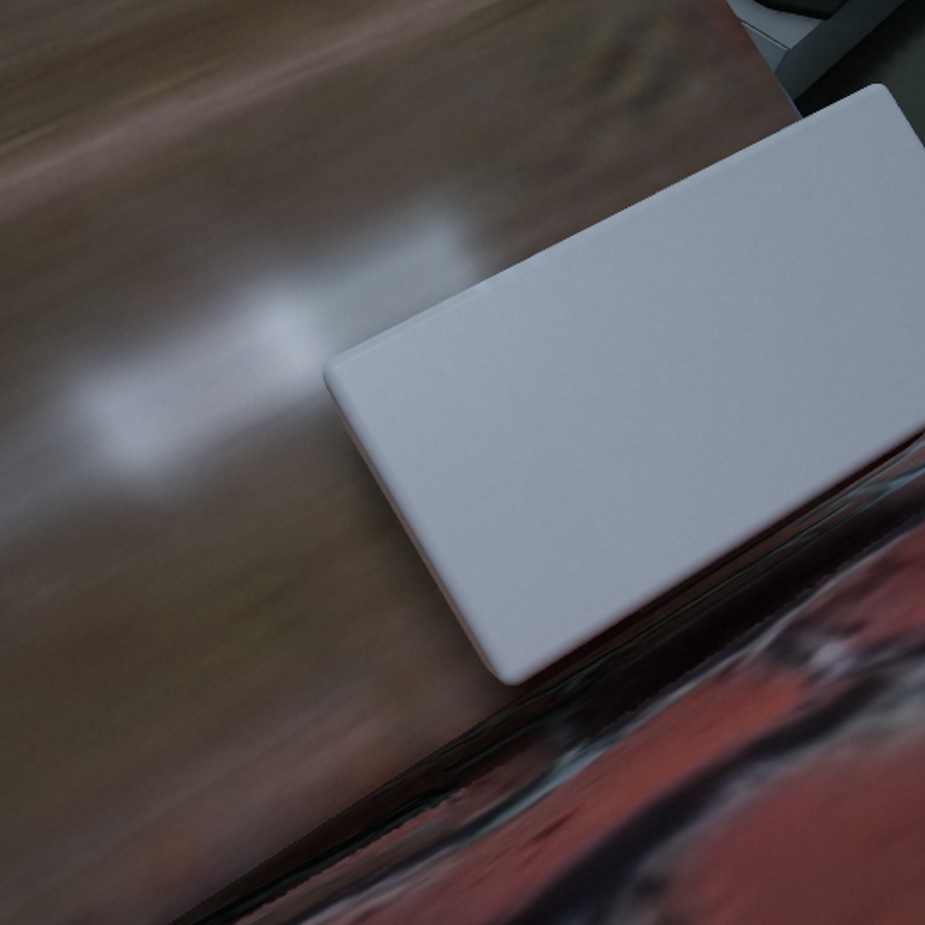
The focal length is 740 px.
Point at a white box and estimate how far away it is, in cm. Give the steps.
Position in the image: (575, 409)
Endpoints: (592, 225), (777, 522)
Size in the image = √((777 − 592)² + (522 − 225)²) = 350 px
Physical size ≈ 7.0 cm
Depth = focal length × physical size / size in the image = 740 × 7.0 / 350 = 14.8 cm
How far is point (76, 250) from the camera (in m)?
0.184
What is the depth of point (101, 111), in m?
0.190
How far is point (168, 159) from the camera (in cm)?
19.1
